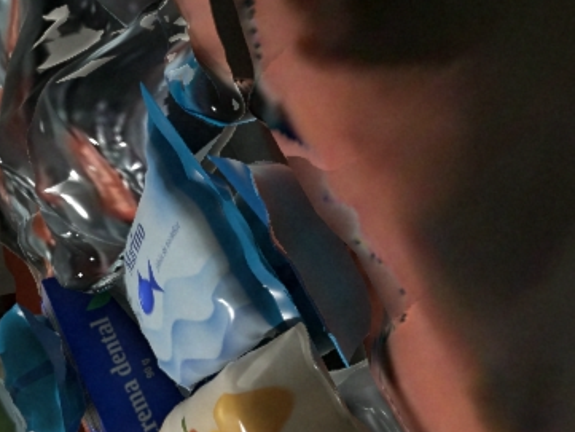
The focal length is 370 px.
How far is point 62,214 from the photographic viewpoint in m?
0.139

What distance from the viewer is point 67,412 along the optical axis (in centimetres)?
14.5

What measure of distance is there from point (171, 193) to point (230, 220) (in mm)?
19

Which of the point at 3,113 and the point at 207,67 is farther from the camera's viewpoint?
the point at 3,113

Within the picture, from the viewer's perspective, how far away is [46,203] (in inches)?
5.40

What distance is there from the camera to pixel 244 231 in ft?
0.316

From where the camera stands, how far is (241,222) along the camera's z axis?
97 millimetres

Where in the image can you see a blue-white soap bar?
(195, 228)

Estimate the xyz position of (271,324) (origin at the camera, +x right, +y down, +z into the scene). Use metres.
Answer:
(-0.004, 0.029, 0.096)

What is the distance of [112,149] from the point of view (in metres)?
0.117

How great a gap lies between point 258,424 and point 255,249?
4.1cm

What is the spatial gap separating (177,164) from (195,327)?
49mm

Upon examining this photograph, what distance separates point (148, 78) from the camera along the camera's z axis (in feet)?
0.374

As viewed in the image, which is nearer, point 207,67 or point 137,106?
point 207,67

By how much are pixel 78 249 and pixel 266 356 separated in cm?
10.2

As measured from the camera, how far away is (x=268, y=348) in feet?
0.290

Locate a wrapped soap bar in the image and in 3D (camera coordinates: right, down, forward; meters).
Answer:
[19,356], at (-0.112, 0.059, 0.156)

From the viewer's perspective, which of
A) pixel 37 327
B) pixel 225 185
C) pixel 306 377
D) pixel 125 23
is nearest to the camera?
pixel 306 377

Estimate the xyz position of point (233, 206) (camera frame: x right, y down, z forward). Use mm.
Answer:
(-14, -2, 99)
